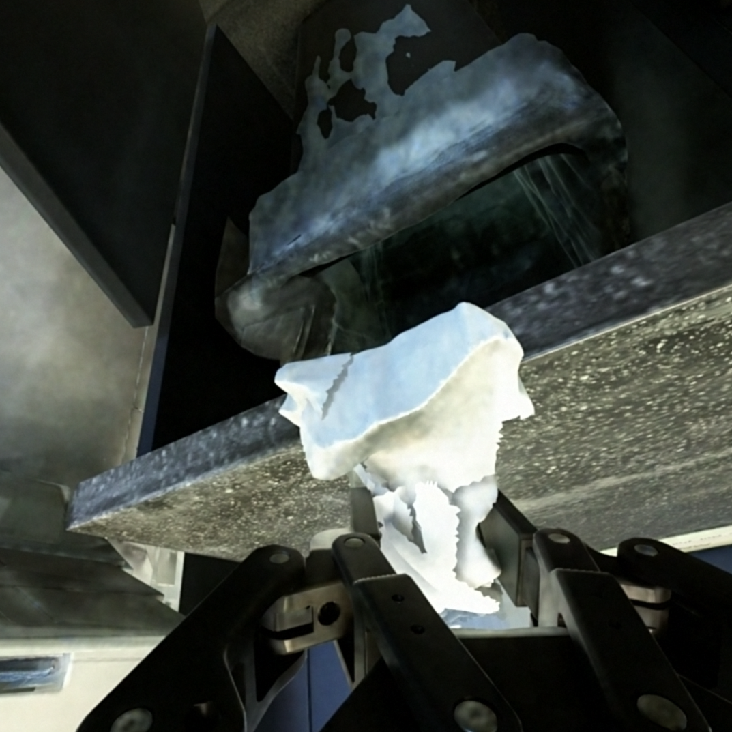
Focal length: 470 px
Input: Which is further into the scene, the paper strip near (689,545) or the spot at (467,522)?
Output: paper strip near (689,545)
Input: which one is more distant the spot at (5,338) or the white crumpled paper near (446,371)
Output: spot at (5,338)
Input: What's the length of the vector from the white crumpled paper near (446,371) to the spot at (232,441)? Measure in cm.
Output: 17.9
